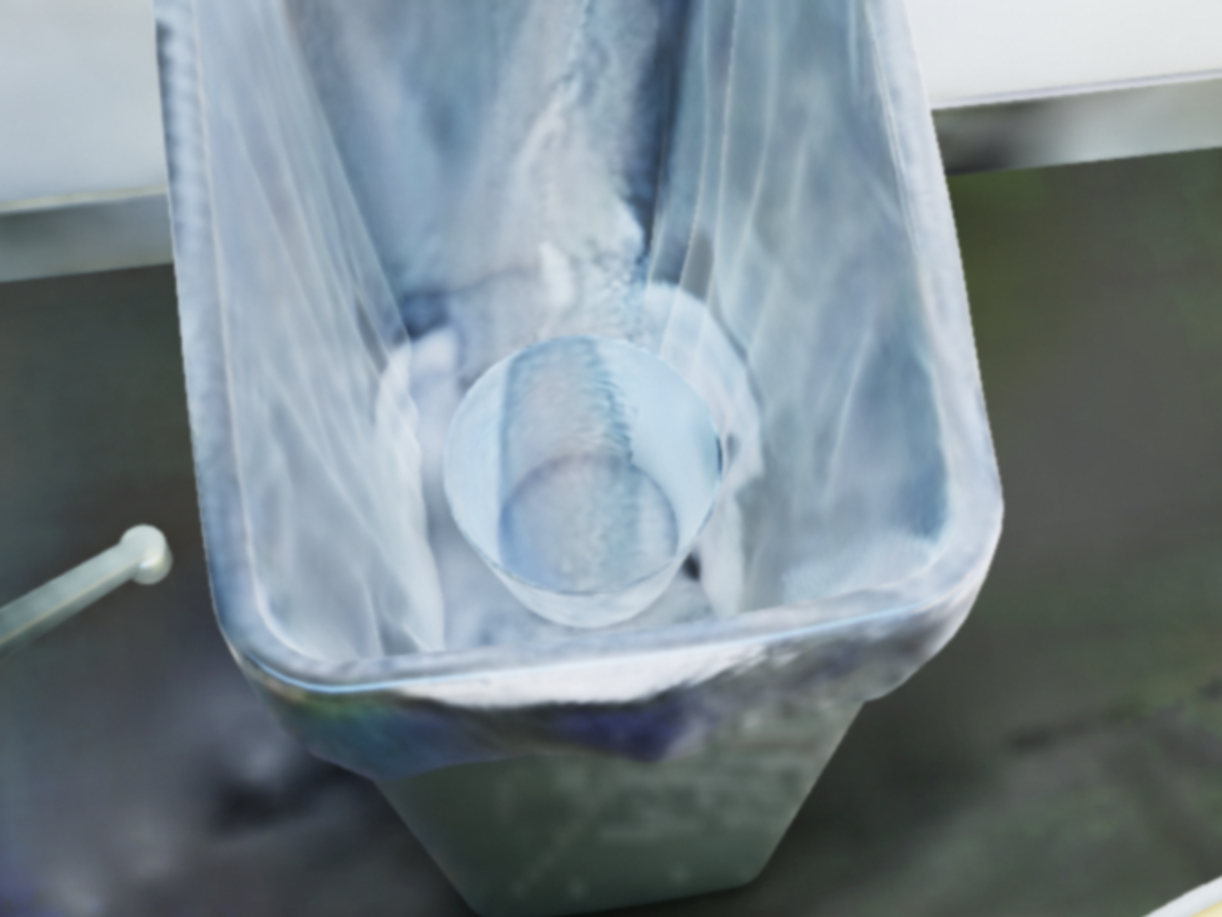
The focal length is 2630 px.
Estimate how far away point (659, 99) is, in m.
1.477
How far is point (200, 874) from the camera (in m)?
1.661
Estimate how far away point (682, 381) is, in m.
1.426
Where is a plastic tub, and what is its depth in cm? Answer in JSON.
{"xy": [553, 493], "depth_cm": 152.6}
